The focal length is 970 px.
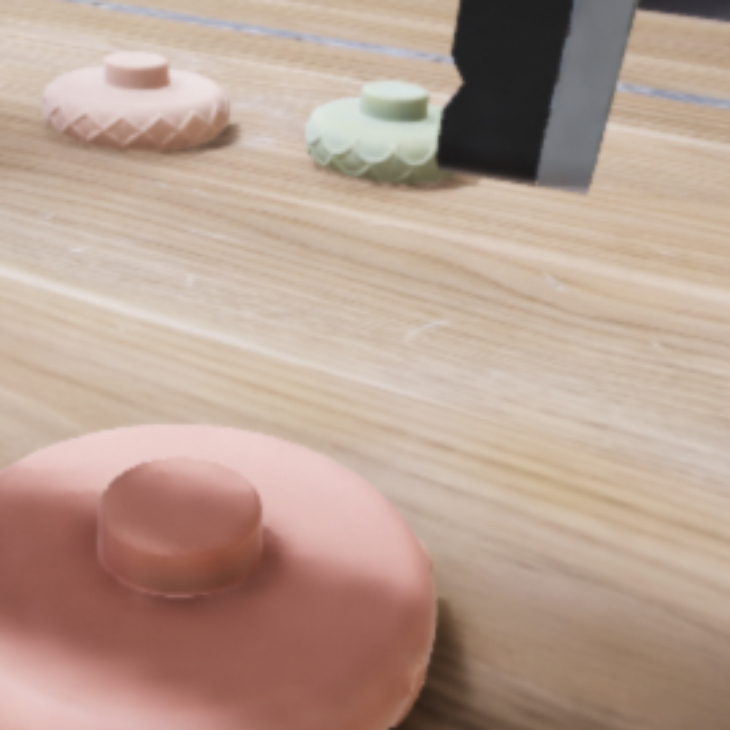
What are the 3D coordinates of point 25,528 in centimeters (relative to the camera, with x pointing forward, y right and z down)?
(15.2, -5.6, 2.7)

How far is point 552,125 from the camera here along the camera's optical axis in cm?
9.3

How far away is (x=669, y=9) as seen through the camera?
78.2 centimetres

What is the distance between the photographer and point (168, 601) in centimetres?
14.0

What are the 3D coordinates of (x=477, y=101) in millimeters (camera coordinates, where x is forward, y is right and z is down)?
(94, 9, -23)

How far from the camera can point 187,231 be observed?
32.2 cm

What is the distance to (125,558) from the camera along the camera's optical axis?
14.1 cm

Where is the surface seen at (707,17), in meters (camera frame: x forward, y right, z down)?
(0.775, 0.238, -0.239)

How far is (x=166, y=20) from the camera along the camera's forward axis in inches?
24.27

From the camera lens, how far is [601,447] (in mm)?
230

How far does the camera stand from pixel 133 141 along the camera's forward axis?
15.11 inches

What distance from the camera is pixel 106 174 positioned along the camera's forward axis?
0.363 m
